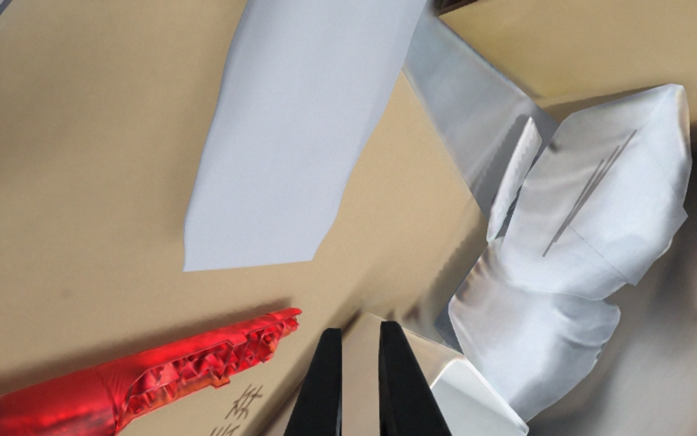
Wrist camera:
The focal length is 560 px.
**Question:** Does point (x=589, y=32) lie left or right of the jaws?
**Answer:** Right, that's it.

**Question:** how far left or right do the fingers have to go to be in line with the flat tapered sleeve seen at (x=293, y=93)
No need to be exact.
**Answer:** 2 centimetres left or so.

**Question:** After going 6 centimetres forward, am I still short of the flat tapered sleeve seen at (x=293, y=93)? Reply YES or NO.
**Answer:** YES

**Question:** What about the white packaging seen at (x=626, y=195), within 16 centimetres of the jaw tips? Reply YES or NO.
**Answer:** NO

**Question:** Would a move to the left bring the gripper in line with point (x=130, y=331)? Reply YES or NO.
**Answer:** YES

**Question:** How far left or right should I steer the arm to line up with point (x=154, y=30)? No need to be exact.
**Answer:** Best guess: 7 centimetres left.

